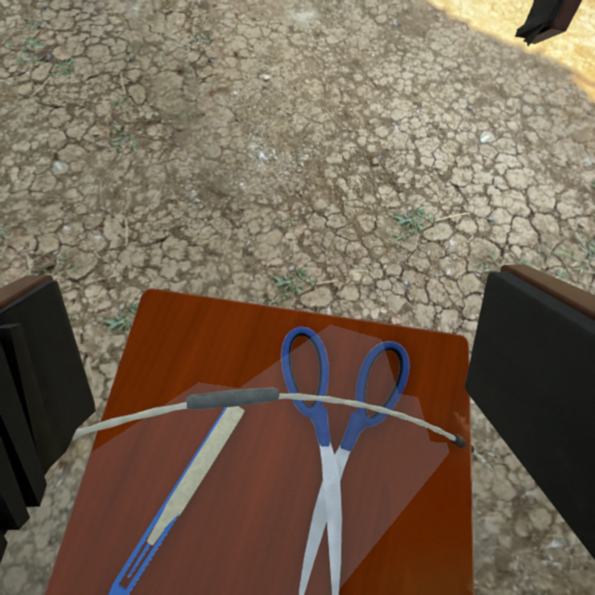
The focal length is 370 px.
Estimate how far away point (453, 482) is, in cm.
24.7
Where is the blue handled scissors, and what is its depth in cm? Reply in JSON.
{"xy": [401, 388], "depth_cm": 26.0}
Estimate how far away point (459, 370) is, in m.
0.28
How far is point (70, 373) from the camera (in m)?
0.06
